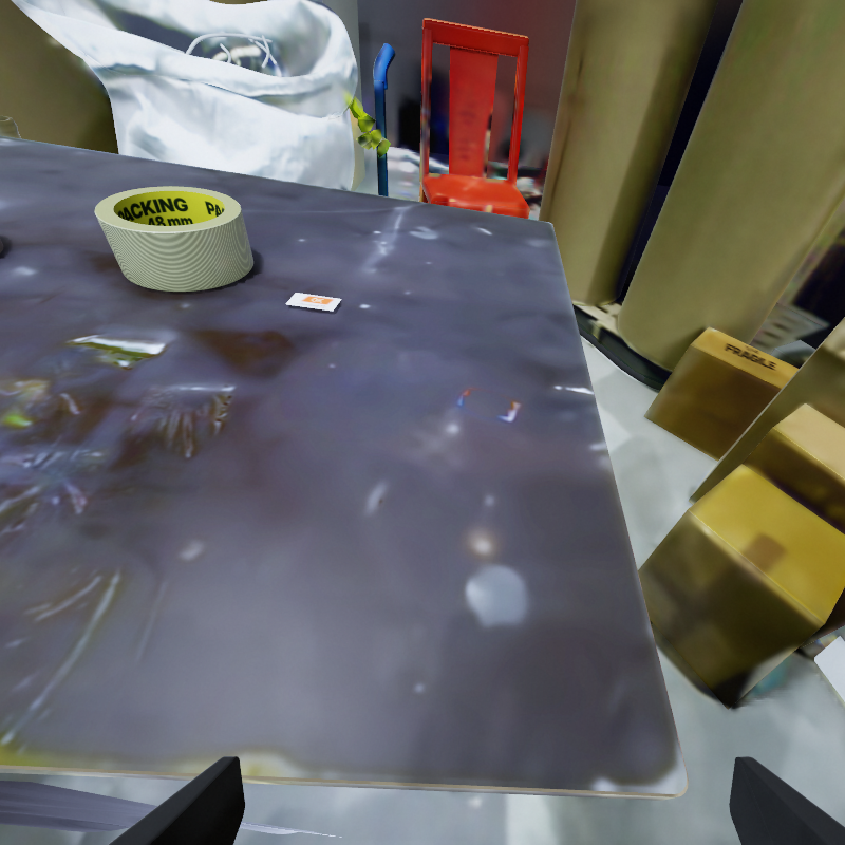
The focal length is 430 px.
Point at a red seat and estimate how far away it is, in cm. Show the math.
Position in the image: (487, 194)
Edges: (420, 117), (521, 119)
Apparent span = sqrt((521 - 420)^2 + (119 - 117)^2) = 101 px
Real span: about 43.5 cm
Depth = focal length * real span / apparent span = 430 * 43.5 / 101 = 185.2 cm
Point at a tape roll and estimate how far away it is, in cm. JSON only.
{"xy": [169, 228], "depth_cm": 32.0}
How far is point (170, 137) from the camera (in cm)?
95.0
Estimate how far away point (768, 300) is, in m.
1.357
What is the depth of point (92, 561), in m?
0.192
